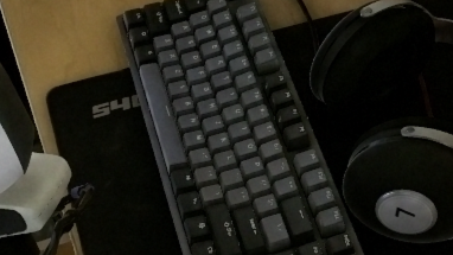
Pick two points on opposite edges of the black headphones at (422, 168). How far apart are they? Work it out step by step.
Physical size ≈ 9.8 cm
Edge pixels: (404, 117), (447, 239)
Size in pixels = sqrt((447 - 404)^2 + (239 - 117)^2) = 129 px
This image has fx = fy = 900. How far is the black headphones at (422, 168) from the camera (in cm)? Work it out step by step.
Distance from the camera = focal length * physical size / size in pixels = 900 * 9.8 / 129 = 68.4 cm
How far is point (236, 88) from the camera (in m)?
0.783
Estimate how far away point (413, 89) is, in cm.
79.6
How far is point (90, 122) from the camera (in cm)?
81.6
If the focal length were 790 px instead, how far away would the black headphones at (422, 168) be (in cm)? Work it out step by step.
Distance from the camera = focal length * physical size / size in pixels = 790 * 9.8 / 129 = 60.0 cm
